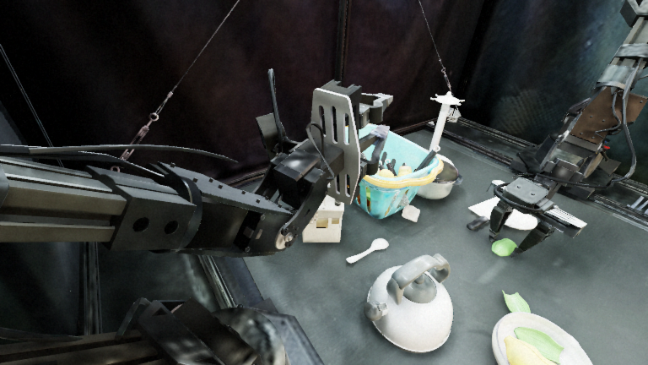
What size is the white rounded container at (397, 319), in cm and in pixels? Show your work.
True span ≈ 13.0 cm
Opposite edges: (363, 307), (452, 301)
Span in pixels = √((452 - 363)² + (307 - 301)²) = 89 px
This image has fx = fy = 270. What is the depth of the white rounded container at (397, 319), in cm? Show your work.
Distance = focal length × true span / span in pixels = 270 × 13.0 / 89 = 39.4 cm
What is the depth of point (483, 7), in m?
0.912
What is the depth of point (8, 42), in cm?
37.4
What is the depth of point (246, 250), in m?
0.204
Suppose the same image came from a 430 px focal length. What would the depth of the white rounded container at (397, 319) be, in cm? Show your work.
Distance = focal length × true span / span in pixels = 430 × 13.0 / 89 = 62.8 cm
